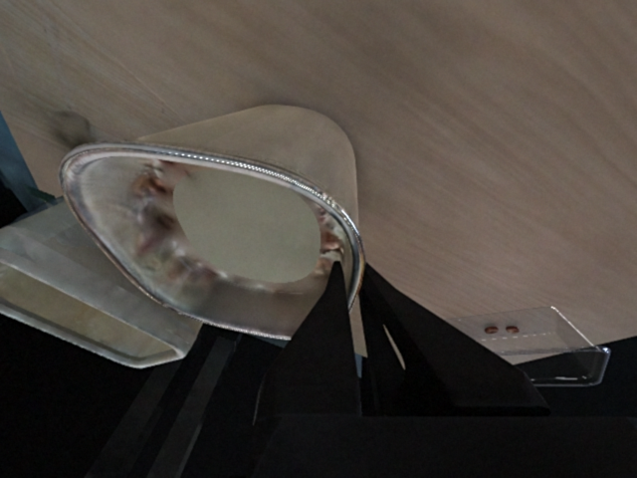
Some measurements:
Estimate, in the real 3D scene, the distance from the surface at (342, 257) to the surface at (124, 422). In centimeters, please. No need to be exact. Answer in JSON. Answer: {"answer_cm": 60}
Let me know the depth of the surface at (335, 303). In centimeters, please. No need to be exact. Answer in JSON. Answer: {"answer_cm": 7}
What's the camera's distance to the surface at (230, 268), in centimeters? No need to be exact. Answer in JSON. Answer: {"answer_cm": 18}
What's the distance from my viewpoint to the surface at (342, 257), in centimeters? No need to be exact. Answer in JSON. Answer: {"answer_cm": 14}
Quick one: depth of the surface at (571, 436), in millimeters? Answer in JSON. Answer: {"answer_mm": 38}
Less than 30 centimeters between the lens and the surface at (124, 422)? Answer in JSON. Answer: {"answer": false}
